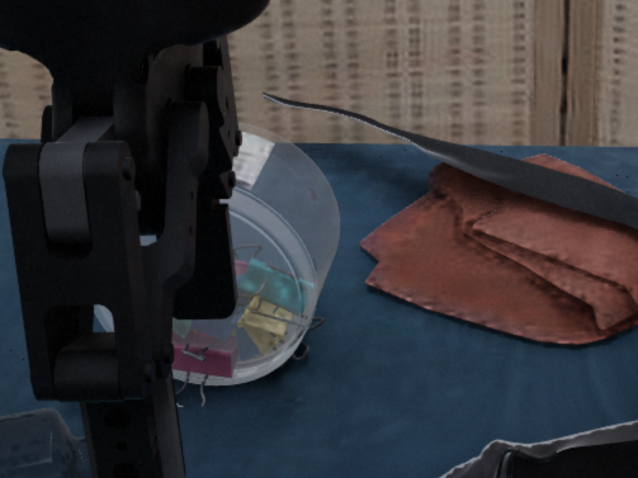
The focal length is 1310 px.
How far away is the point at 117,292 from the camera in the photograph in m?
0.29

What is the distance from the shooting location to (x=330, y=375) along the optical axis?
1.978ft

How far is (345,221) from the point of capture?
0.72 m

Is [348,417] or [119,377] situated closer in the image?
[119,377]

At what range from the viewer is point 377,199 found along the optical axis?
733 mm

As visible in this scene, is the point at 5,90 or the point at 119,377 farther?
the point at 5,90

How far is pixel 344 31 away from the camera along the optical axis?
1254 millimetres

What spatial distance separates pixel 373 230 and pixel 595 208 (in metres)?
0.12

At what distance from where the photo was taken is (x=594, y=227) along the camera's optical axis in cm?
65.4

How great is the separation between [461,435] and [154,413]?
258 millimetres

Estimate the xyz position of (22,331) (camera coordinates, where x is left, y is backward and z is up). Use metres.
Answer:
(0.143, -0.652, -0.045)

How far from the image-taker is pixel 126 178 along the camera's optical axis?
282 millimetres

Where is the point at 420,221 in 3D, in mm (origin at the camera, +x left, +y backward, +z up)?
(-54, -697, 9)

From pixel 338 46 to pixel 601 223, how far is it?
64.7 cm

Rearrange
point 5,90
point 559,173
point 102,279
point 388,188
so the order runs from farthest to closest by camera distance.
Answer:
point 5,90
point 388,188
point 559,173
point 102,279

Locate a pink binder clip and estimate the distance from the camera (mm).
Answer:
[183, 354], 597 mm

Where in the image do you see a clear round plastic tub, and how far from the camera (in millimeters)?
(319, 231), 585 millimeters

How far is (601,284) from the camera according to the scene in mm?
624

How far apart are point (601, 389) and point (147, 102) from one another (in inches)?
13.09
